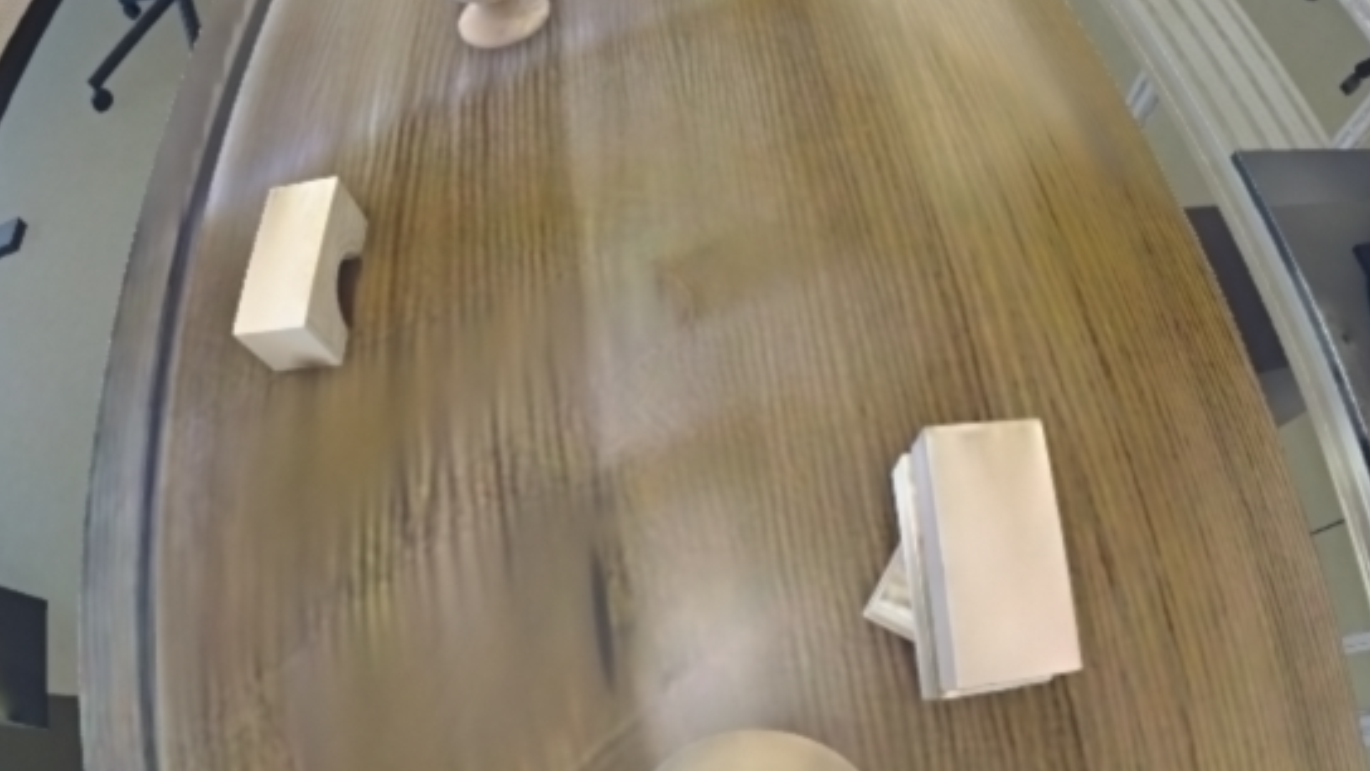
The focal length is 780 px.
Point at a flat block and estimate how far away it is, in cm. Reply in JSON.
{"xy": [1016, 532], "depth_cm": 16.3}
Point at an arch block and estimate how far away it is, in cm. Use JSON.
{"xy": [290, 230], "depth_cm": 22.5}
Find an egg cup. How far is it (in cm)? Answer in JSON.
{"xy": [504, 13], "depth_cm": 29.3}
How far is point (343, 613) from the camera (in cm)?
20.4
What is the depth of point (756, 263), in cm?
25.9
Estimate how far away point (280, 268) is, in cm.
21.9
